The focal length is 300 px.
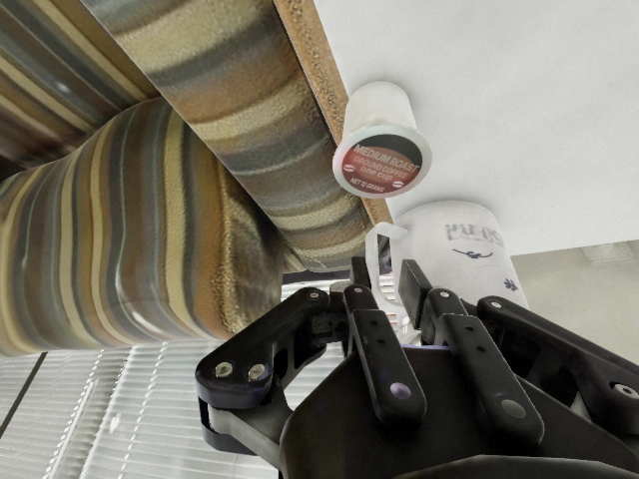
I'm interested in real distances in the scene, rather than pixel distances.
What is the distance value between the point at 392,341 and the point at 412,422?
2.4cm

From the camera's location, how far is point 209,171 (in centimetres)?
34.7

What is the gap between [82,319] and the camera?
0.415 meters

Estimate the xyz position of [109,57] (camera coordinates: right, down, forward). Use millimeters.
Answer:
(-280, -243, 398)

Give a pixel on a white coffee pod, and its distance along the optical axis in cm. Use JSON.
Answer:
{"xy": [363, 104], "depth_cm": 15.3}

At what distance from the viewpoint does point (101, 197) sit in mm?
397

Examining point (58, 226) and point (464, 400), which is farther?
point (58, 226)

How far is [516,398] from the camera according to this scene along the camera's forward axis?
7.0cm

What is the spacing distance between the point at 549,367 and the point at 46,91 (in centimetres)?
65.0

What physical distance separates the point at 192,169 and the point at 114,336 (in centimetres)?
26.2

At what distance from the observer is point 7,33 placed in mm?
378

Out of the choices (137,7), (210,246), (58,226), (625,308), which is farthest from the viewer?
(625,308)

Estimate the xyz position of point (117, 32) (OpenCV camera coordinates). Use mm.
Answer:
(-132, -136, 195)

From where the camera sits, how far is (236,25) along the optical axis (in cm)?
19.4

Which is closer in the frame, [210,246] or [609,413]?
[609,413]

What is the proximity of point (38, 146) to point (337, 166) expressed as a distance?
65.3 centimetres

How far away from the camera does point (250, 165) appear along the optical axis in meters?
0.285

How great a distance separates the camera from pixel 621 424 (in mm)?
76
